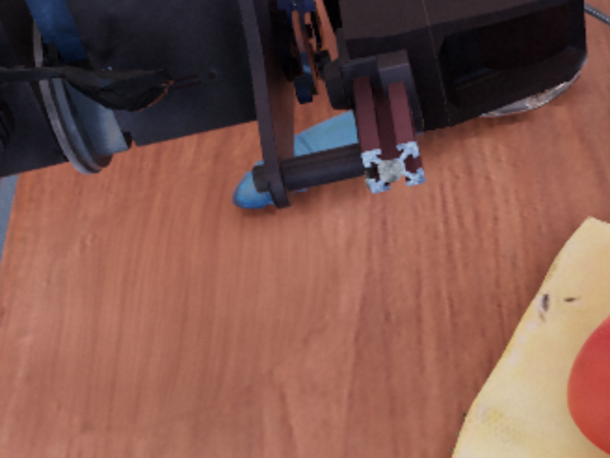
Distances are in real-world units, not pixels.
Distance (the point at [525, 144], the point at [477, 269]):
6.1 cm
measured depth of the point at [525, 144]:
42.6 cm
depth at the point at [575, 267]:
37.2 cm
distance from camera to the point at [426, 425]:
35.1 cm
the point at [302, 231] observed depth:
41.6 cm
